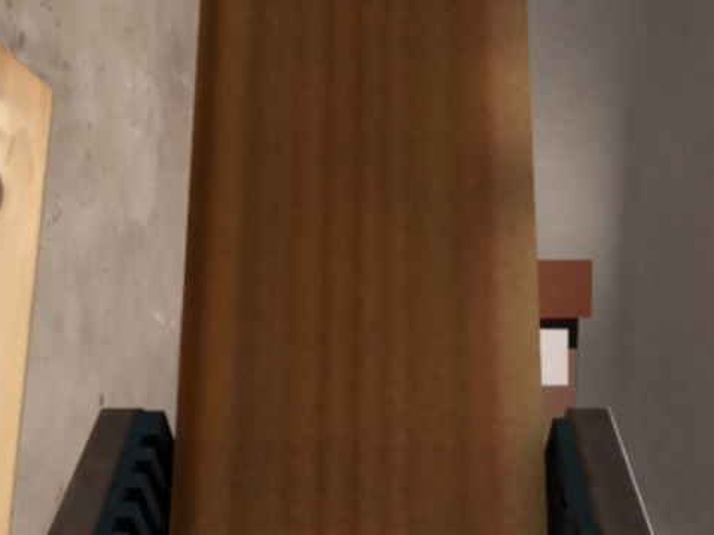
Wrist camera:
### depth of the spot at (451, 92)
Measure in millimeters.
About 104 mm.

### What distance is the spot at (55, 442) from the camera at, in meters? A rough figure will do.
The spot at (55, 442) sits about 1.52 m away.

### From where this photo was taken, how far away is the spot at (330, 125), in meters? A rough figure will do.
About 0.10 m.

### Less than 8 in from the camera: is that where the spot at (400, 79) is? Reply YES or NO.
YES.

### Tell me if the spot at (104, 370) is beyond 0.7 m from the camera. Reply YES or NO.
YES.

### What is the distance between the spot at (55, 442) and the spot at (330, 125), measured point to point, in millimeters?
Looks like 1599 mm.

